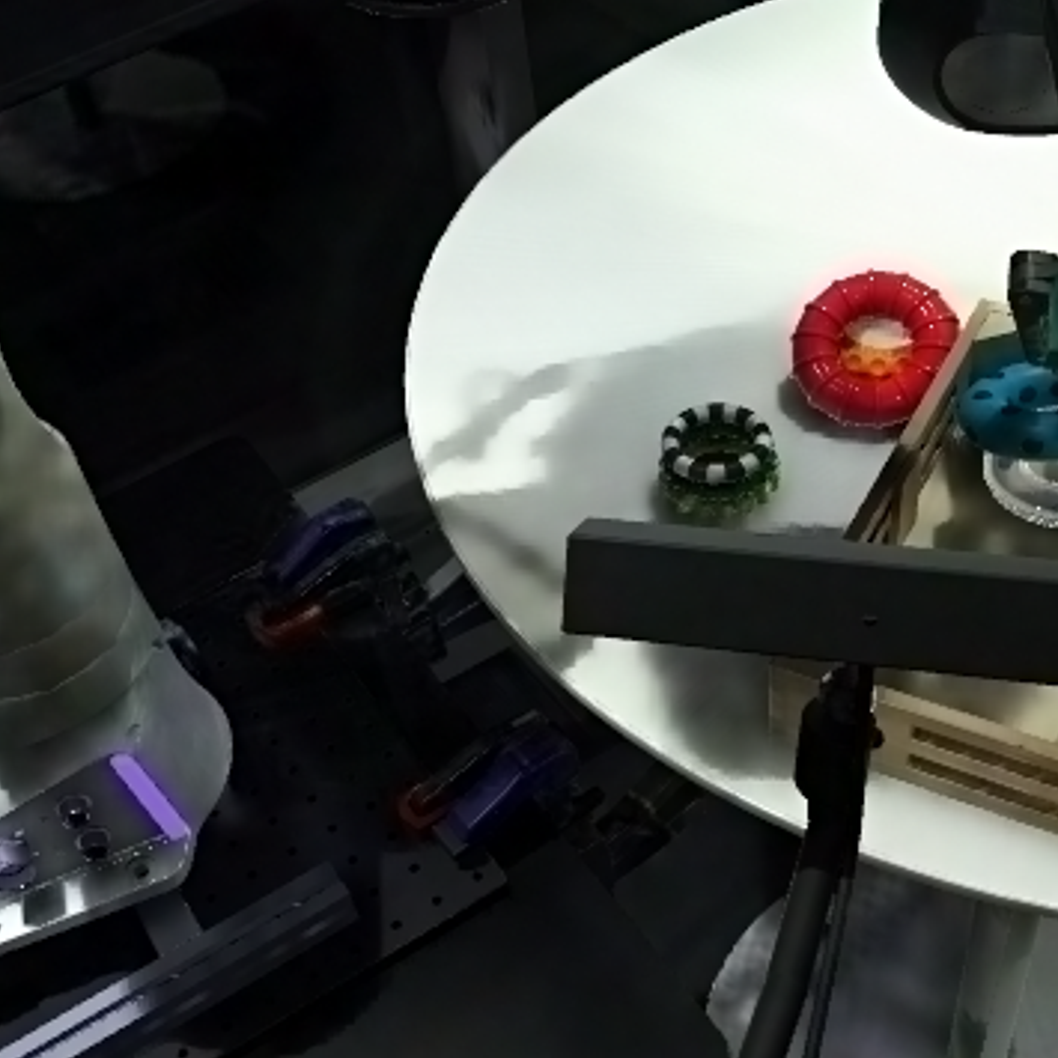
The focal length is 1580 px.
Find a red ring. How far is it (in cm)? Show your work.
Position in the image: (815, 329)
Edge pixels: (827, 413), (908, 277)
Size in pixels = sqrt((908 - 827)^2 + (413 - 277)^2) = 158 px
Actual size: about 9.1 cm
Distance = focal length * actual size / size in pixels = 1580 * 9.1 / 158 = 91.0 cm
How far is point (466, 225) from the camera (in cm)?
110.3
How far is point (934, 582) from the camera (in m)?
0.44
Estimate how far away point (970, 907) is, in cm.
186.6
